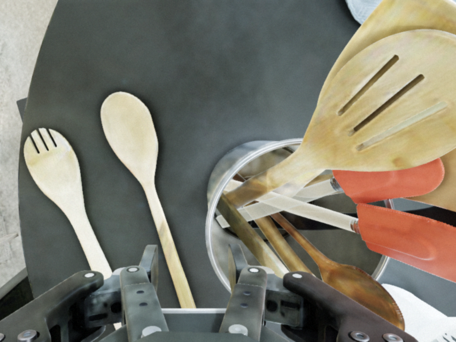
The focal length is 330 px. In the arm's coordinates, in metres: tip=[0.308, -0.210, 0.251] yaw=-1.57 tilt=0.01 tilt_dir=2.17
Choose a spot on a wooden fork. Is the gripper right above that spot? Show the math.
Wooden fork: pixel (55, 173)
Spot straight below the gripper: (193, 192)
Offset right in the image: about -0.167 m
Offset up in the image: about 0.025 m
Image right, in the arm's axes = (cos(yaw), sin(yaw)) = (cos(-1.57), sin(-1.57)) = (0.001, -1.000)
Image up, in the arm's axes = (-sin(yaw), cos(yaw)) = (1.000, 0.001)
Move = offset right * image right + offset up * image up = -0.167 * (0.001, -1.000) + 0.025 * (1.000, 0.001) = (0.025, 0.167) m
New position = tip + move = (0.308, -0.210) + (0.025, 0.167) = (0.333, -0.043) m
Distance to move = sqrt(0.025^2 + 0.167^2) = 0.169 m
Lined up (within 0.02 m)? 0.169 >= 0.02, so no
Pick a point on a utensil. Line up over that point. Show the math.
Utensil: pixel (270, 230)
Spot straight below the gripper: (193, 192)
Offset right in the image: about 0.075 m
Offset up in the image: about -0.020 m
Image right, in the arm's axes = (cos(yaw), sin(yaw)) = (cos(-1.57), sin(-1.57)) = (0.001, -1.000)
Image up, in the arm's axes = (-sin(yaw), cos(yaw)) = (1.000, 0.001)
Move = offset right * image right + offset up * image up = 0.075 * (0.001, -1.000) + (-0.020) * (1.000, 0.001) = (-0.020, -0.075) m
New position = tip + move = (0.308, -0.210) + (-0.020, -0.075) = (0.288, -0.285) m
Distance to move = sqrt((-0.020)^2 + (-0.075)^2) = 0.078 m
Lined up to begin with (within 0.02 m)? 0.078 >= 0.02, so no
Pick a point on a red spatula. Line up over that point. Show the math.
Red spatula: pixel (419, 236)
Spot straight below the gripper: (193, 192)
Offset right in the image: about 0.144 m
Offset up in the image: about 0.009 m (as if seen from straight overhead; perspective puts the point's pixel below the landing spot)
Image right, in the arm's axes = (cos(yaw), sin(yaw)) = (cos(-1.57), sin(-1.57)) = (0.001, -1.000)
Image up, in the arm's axes = (-sin(yaw), cos(yaw)) = (1.000, 0.001)
Move = offset right * image right + offset up * image up = 0.144 * (0.001, -1.000) + 0.009 * (1.000, 0.001) = (0.009, -0.144) m
New position = tip + move = (0.308, -0.210) + (0.009, -0.144) = (0.317, -0.354) m
Distance to move = sqrt(0.009^2 + (-0.144)^2) = 0.144 m
Lined up to begin with (within 0.02 m)? 0.144 >= 0.02, so no
